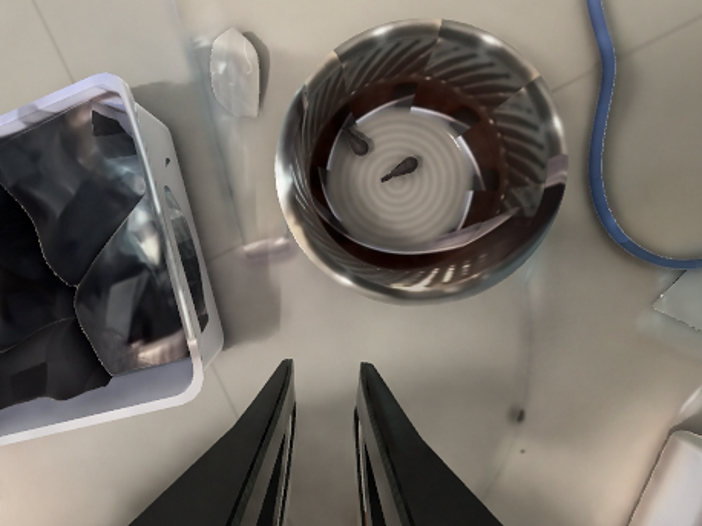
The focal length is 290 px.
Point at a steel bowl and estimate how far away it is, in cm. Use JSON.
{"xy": [454, 71], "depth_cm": 19.5}
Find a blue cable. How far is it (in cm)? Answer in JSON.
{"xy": [616, 230], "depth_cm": 22.0}
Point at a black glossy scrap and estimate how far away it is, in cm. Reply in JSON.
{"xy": [82, 181], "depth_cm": 20.0}
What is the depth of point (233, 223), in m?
0.249
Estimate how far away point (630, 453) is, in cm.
23.1
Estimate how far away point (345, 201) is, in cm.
23.8
